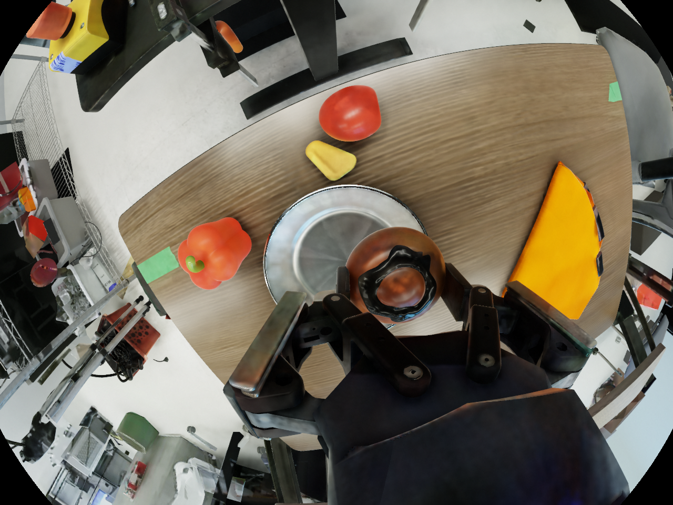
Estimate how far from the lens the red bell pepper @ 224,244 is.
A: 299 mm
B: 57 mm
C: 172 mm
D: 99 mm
C
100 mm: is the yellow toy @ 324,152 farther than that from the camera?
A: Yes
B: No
A
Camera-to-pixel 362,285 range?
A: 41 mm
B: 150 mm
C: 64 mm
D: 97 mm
B
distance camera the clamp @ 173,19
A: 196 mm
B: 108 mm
B
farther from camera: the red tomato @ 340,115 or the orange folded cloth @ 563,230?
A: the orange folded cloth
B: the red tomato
A
